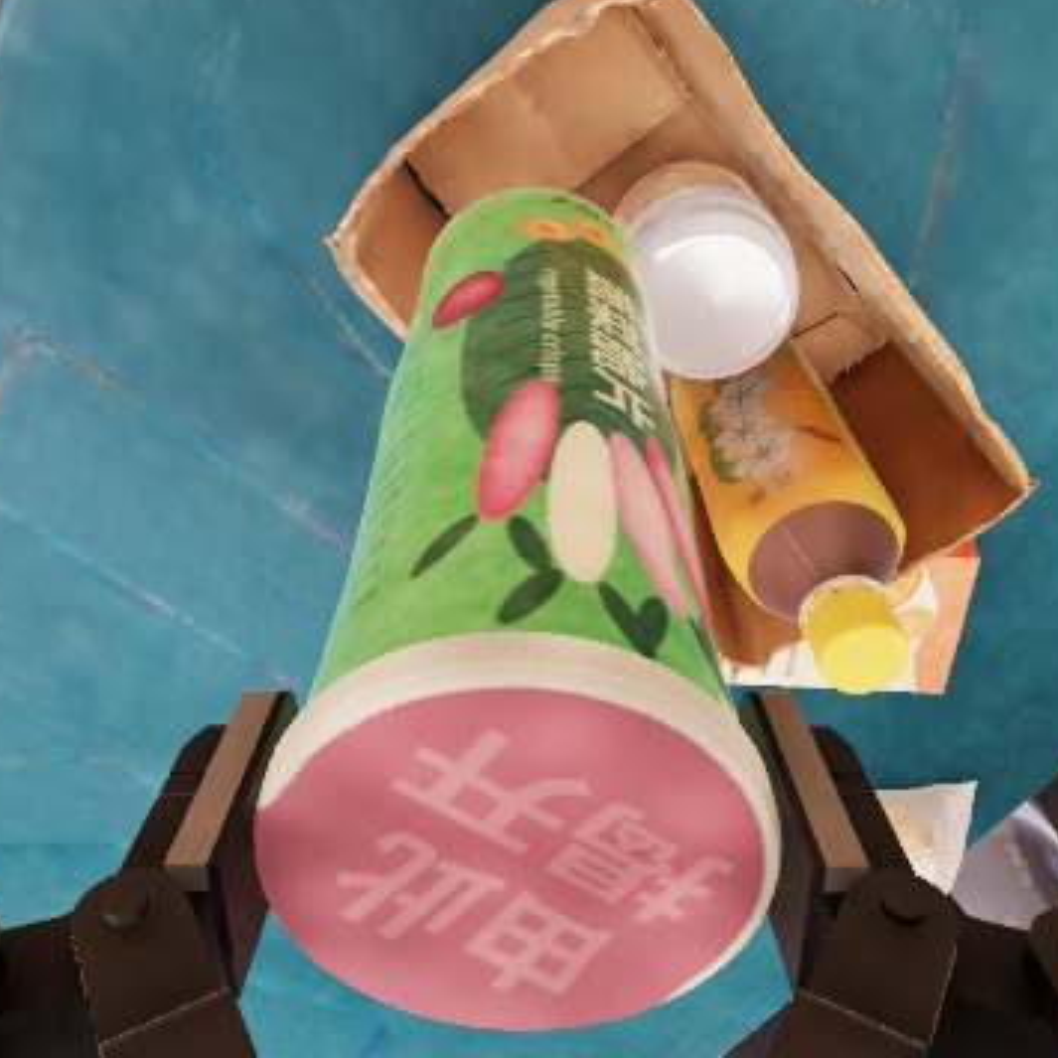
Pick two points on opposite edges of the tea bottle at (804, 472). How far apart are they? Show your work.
Actual size ≈ 6.2 cm
Endpoints: (706, 510), (860, 452)
Size in the image = √((860 - 706)² + (510 - 452)²) = 165 px
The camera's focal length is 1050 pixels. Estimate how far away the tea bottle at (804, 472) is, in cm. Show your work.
Depth = focal length × actual size / size in the image = 1050 × 6.2 / 165 = 39.5 cm
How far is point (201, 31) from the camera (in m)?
0.445
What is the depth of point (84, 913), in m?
0.115
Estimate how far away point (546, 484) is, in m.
0.162
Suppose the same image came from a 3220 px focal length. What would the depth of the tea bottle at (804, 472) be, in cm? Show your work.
Depth = focal length × actual size / size in the image = 3220 × 6.2 / 165 = 121.0 cm
